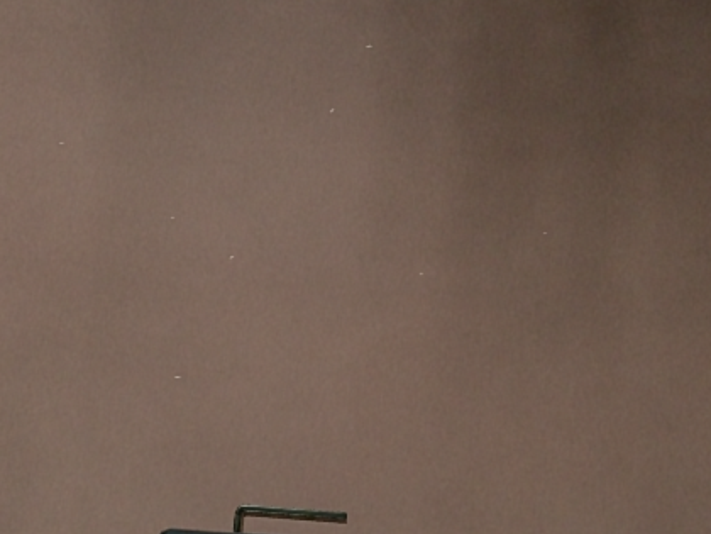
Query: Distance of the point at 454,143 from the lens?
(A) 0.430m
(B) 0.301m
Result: (A) 0.430m
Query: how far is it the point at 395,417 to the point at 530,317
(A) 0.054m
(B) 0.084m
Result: (A) 0.054m
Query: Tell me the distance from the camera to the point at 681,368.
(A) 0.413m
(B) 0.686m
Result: (A) 0.413m
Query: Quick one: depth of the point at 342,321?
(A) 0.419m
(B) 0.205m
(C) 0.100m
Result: (A) 0.419m
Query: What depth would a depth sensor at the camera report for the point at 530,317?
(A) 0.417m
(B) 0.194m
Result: (A) 0.417m
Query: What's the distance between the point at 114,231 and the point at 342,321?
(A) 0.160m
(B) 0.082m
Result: (B) 0.082m
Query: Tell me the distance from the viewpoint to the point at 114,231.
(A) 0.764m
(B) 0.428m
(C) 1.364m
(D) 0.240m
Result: (B) 0.428m
